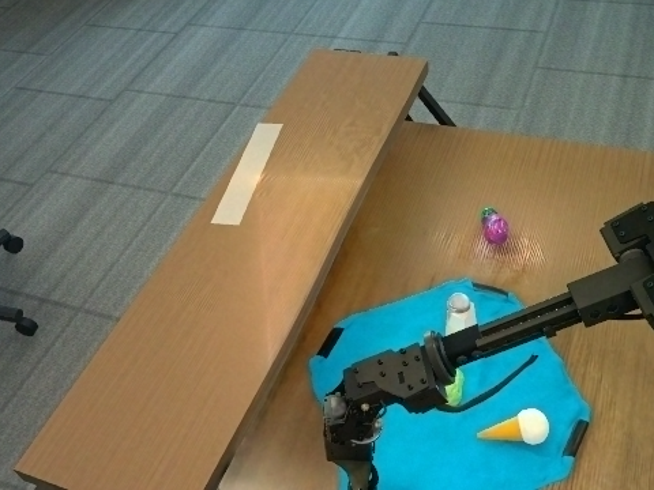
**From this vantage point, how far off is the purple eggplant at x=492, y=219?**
1.010 m

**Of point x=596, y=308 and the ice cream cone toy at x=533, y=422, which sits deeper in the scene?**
the ice cream cone toy at x=533, y=422

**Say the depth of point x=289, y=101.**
1.115 m

